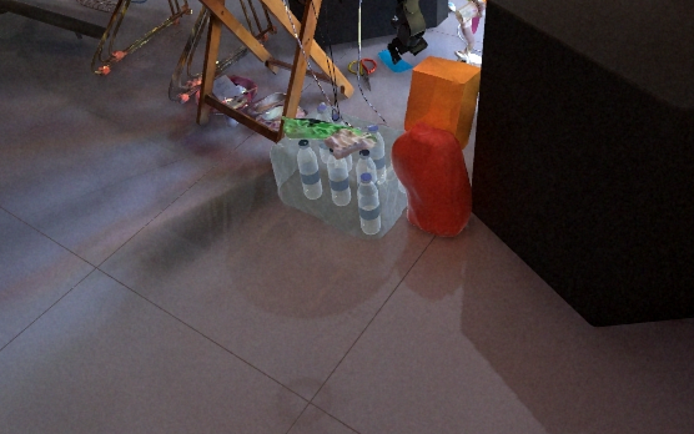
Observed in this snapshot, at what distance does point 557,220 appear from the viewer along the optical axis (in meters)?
1.275

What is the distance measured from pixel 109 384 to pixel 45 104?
51.87 inches

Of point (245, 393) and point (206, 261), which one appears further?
point (206, 261)

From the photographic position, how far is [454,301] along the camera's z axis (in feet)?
4.664

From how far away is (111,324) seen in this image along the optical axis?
147.8 cm

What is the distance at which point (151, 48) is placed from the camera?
2422mm

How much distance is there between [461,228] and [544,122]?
42.4 cm

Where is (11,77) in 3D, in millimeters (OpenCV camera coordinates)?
(-1355, -562, 2368)

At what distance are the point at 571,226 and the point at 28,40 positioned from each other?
2.441 meters

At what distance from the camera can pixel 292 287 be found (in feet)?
4.924

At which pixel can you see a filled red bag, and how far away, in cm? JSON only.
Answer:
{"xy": [438, 129], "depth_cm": 138.6}

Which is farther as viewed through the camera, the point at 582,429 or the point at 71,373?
the point at 71,373

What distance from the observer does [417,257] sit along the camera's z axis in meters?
1.527

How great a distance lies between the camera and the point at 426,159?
1.372 m

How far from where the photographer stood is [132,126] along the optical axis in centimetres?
205.6

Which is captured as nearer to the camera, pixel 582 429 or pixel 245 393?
pixel 582 429

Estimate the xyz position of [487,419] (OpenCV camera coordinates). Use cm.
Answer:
(29.6, 42.8, 121.1)

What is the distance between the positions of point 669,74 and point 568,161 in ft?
0.853
